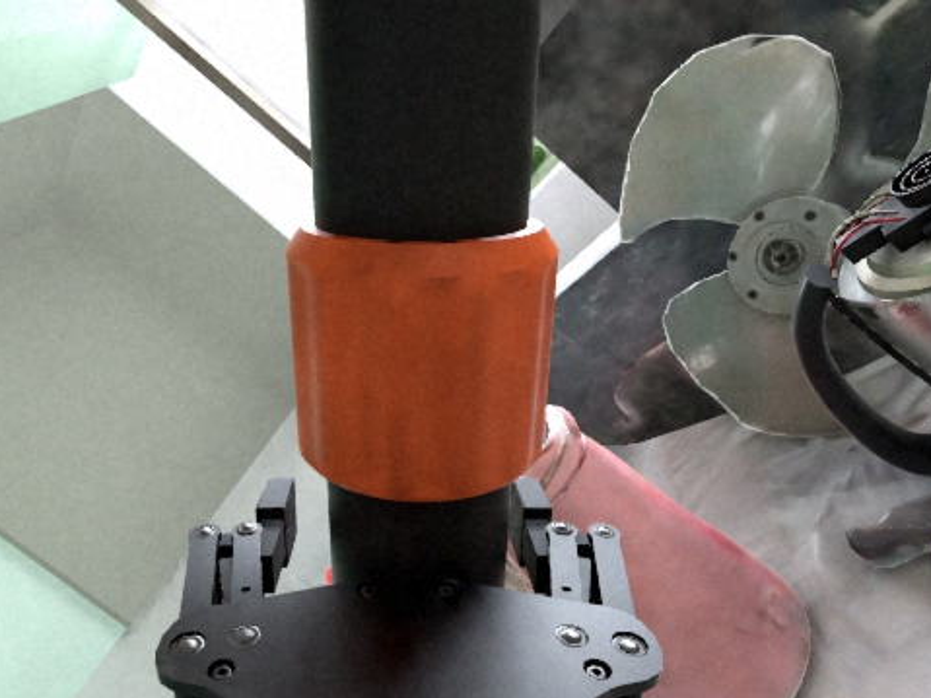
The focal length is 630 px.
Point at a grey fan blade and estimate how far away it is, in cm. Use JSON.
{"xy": [757, 154], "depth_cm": 58.9}
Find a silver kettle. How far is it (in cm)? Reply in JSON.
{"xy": [914, 290], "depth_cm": 36.9}
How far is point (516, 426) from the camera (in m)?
0.125
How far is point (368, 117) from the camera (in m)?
0.106
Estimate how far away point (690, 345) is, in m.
0.708
